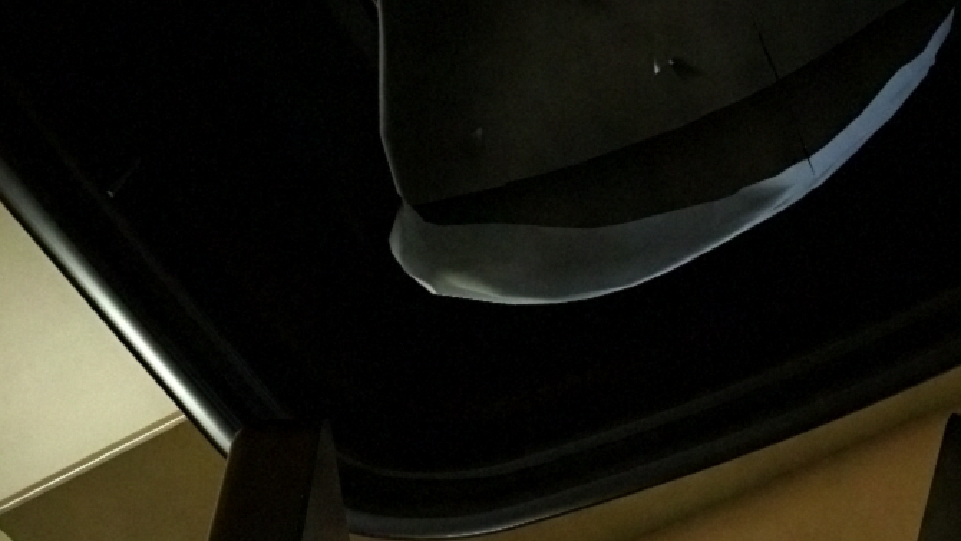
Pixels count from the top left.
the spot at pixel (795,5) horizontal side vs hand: right
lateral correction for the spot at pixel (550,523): left
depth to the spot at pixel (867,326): 7.3 inches
